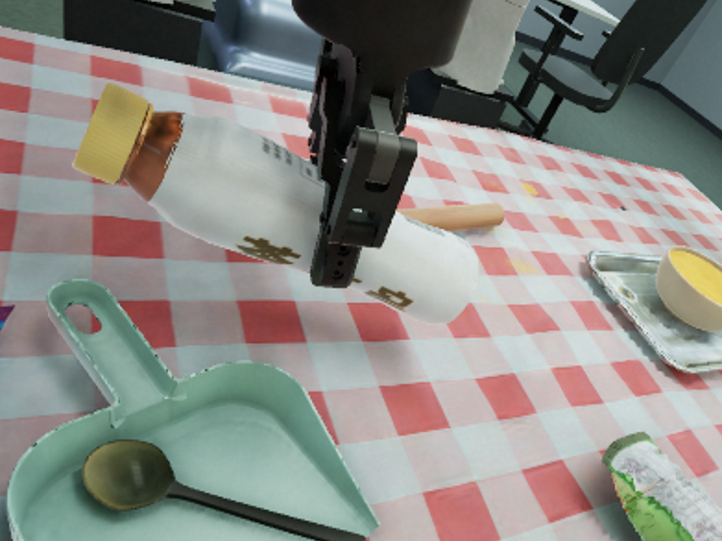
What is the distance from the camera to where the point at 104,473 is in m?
0.267

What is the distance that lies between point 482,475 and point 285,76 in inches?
26.32

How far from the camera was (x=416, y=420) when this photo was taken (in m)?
0.354

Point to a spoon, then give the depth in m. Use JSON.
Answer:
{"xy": [120, 475], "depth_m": 0.272}

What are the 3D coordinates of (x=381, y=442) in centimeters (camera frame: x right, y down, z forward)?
(1.5, 10.6, 33.3)

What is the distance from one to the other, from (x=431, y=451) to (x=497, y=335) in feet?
0.479

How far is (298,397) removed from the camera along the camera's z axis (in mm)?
310

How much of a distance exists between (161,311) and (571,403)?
30.4cm

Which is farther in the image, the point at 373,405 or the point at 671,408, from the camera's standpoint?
the point at 671,408

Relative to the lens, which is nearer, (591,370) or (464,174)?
(591,370)

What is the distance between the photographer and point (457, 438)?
0.350 metres

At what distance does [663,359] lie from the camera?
489mm

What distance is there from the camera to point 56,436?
25.5cm

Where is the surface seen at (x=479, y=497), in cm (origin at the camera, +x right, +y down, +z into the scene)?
(7.4, 14.0, 31.9)

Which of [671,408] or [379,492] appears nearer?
[379,492]

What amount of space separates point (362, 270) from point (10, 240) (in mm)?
219

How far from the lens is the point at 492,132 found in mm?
801

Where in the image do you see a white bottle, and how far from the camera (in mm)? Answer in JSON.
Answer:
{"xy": [270, 211], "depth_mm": 278}

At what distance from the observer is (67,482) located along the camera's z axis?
0.878 feet

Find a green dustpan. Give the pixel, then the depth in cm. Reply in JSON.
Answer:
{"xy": [231, 432], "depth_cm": 30.8}
